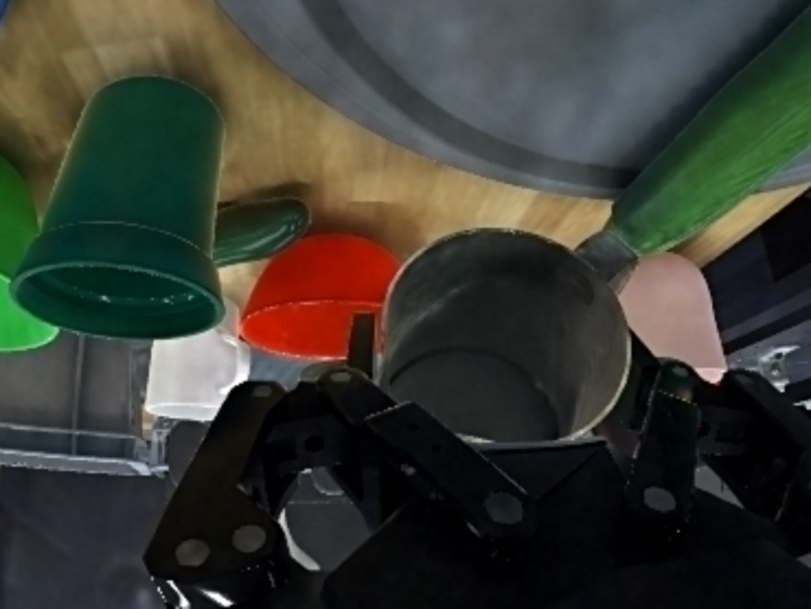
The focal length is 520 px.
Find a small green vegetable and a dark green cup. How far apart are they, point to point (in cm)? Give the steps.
Small green vegetable: at (237, 224), depth ≈ 23.8 cm
Dark green cup: at (136, 285), depth ≈ 18.8 cm
Difference in the image plane ≈ 4.1 cm
Depth difference = 23.8 − 18.8 = 5.0 cm
Distance = √(difference in the image plane² + depth difference²) = √(4.1² + 5.0²) = 6.5 cm
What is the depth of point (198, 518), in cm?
7.7
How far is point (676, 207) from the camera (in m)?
0.20
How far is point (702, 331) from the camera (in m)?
0.29
